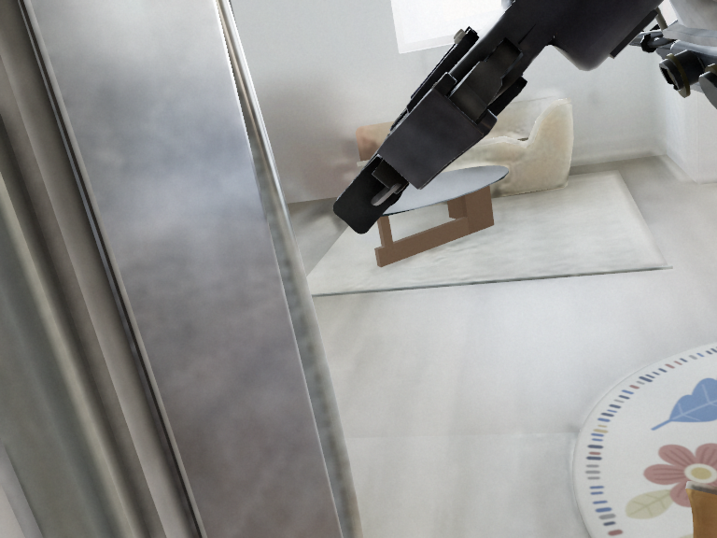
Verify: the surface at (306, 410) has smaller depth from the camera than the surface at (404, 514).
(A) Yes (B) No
(A) Yes
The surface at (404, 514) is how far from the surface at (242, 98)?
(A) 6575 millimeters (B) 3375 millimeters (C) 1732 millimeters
(C) 1732 millimeters
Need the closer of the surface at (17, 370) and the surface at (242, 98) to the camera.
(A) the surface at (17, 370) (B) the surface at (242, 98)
(A) the surface at (17, 370)
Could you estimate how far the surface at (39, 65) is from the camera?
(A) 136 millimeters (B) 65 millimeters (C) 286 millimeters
(A) 136 millimeters
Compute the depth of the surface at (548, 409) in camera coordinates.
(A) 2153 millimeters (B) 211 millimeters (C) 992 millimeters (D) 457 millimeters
(A) 2153 millimeters
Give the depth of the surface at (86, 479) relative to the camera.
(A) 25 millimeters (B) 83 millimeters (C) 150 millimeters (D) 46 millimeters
(C) 150 millimeters
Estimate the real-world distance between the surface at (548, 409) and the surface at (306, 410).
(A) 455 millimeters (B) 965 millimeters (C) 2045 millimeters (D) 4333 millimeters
(C) 2045 millimeters
